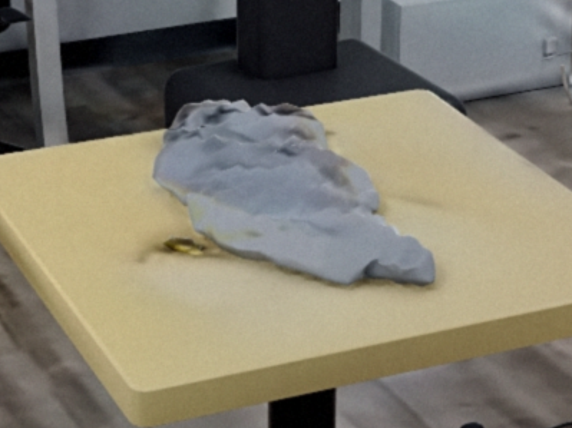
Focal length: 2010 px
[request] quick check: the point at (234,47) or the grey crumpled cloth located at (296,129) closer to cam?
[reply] The grey crumpled cloth located at (296,129)
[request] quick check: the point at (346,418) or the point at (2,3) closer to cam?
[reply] The point at (346,418)
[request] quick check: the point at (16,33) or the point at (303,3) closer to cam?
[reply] The point at (303,3)
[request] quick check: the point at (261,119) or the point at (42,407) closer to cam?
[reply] The point at (261,119)
